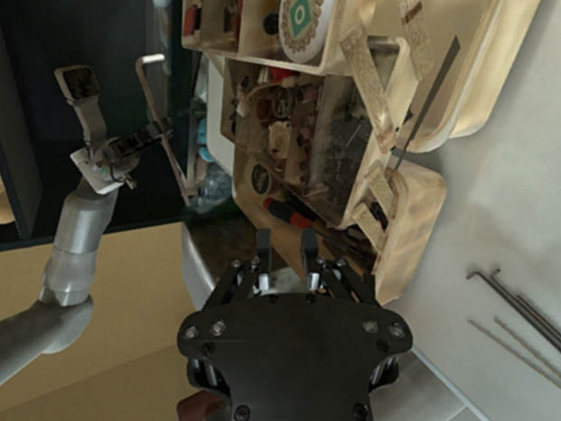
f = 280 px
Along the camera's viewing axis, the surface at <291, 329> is 11 centimetres out.
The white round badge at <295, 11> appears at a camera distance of 18 centimetres.
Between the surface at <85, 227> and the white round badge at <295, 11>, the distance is 54 centimetres.
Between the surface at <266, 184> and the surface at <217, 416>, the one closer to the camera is the surface at <217, 416>.
